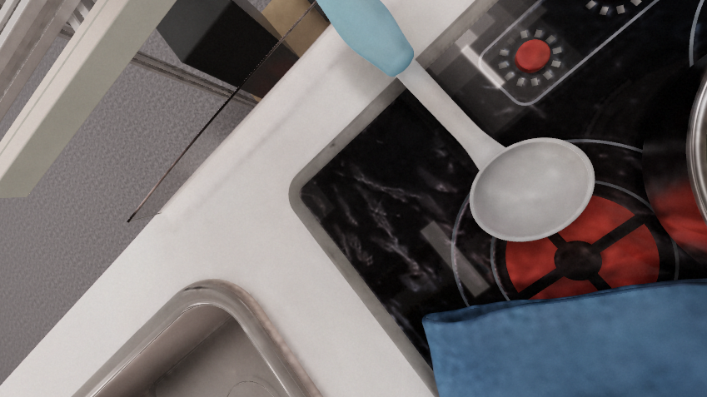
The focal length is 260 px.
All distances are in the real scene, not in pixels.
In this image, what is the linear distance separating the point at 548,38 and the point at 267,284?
16.9 centimetres

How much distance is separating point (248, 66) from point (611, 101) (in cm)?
71.0

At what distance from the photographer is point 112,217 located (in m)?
1.161

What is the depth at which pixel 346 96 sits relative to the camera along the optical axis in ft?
0.403

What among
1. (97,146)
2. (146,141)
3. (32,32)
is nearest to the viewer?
(32,32)

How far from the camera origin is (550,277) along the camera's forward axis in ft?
0.313

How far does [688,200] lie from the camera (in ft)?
0.212

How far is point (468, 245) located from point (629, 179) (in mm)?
62

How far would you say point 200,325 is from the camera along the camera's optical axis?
0.668 feet

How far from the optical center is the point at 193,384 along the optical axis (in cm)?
25.7

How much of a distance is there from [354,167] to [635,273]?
0.115m

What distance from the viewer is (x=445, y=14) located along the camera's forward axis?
0.343 feet

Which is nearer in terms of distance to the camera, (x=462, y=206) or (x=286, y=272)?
(x=462, y=206)

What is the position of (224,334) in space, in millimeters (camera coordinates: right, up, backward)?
(-107, -114, -242)

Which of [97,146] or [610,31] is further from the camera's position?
[97,146]

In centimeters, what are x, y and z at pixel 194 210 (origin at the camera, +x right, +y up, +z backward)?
(-8.8, -0.6, -15.8)

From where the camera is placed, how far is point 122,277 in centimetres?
18.1

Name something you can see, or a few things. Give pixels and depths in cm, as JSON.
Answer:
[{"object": "scoop", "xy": [539, 193], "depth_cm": 9.1}]
